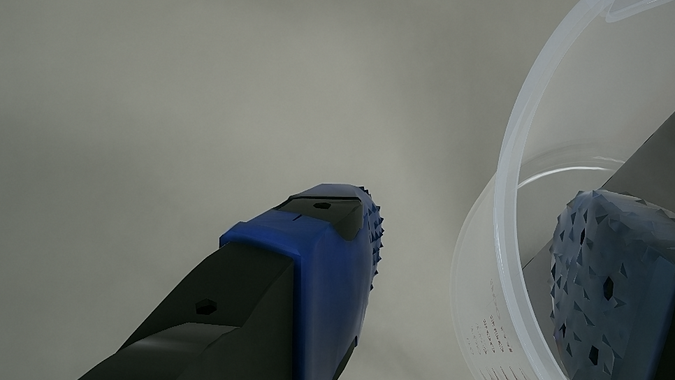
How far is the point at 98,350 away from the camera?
193mm

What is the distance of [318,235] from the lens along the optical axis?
91 mm

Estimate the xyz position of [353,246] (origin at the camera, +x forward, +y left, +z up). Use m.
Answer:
(0.101, -0.002, -0.007)

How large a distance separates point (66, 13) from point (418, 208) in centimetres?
9.7

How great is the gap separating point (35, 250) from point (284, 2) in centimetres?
8.4

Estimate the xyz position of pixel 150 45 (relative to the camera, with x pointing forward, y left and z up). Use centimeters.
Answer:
(21.0, 4.5, 3.5)

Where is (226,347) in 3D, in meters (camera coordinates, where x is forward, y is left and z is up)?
(0.077, 0.010, -0.014)

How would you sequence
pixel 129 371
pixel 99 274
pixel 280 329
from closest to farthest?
pixel 129 371, pixel 280 329, pixel 99 274

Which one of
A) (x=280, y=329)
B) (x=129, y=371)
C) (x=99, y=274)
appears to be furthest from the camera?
(x=99, y=274)

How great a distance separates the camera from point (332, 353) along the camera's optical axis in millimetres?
104

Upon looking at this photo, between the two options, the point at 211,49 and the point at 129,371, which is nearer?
the point at 129,371

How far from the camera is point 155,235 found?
0.654 ft

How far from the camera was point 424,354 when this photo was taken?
19.7 cm

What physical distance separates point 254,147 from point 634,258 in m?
0.126

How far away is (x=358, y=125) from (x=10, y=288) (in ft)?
0.289

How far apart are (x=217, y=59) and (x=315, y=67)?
24mm

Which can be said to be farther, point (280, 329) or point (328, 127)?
point (328, 127)

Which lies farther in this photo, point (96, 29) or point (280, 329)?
point (96, 29)

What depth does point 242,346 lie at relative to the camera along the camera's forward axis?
81mm

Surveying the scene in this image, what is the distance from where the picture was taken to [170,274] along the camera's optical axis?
198mm

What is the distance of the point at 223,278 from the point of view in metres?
0.086

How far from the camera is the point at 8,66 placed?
0.676 ft
